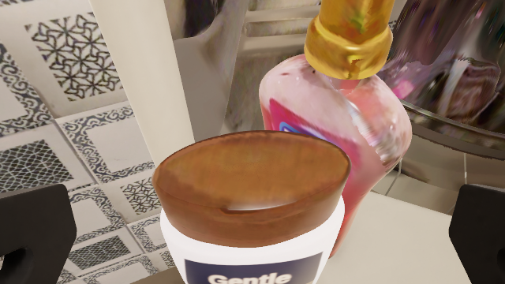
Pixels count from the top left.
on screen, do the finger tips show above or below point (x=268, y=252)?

above

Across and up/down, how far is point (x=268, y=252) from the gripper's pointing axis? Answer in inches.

right by 0.2 inches, down by 1.8 inches

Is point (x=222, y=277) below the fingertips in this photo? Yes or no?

yes

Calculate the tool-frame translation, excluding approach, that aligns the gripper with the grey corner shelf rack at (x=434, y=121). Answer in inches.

right by 8.9 inches, down by 3.6 inches

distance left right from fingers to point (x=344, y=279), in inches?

right by 3.2 inches

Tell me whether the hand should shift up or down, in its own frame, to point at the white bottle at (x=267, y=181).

down

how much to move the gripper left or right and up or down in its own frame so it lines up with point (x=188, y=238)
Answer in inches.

left by 1.1 inches, down by 1.6 inches

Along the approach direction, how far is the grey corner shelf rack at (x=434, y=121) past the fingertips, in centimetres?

roughly 32.3 centimetres

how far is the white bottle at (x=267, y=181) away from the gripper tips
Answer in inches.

roughly 1.4 inches

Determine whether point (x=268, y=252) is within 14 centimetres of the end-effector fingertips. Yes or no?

yes

